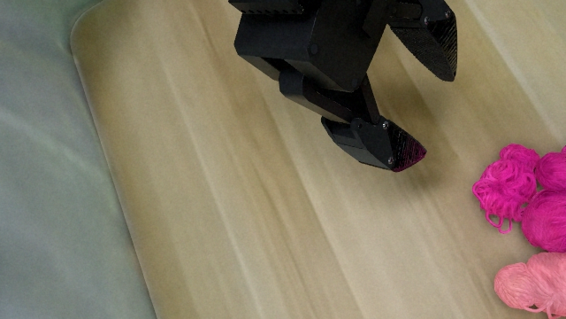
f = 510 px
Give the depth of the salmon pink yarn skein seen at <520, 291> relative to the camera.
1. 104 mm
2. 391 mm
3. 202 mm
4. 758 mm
2
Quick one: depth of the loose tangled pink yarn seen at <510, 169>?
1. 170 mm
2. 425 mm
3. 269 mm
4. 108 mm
2
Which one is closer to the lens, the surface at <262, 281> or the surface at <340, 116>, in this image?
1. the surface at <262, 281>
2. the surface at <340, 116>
2
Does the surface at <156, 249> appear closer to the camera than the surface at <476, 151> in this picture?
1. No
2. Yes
1
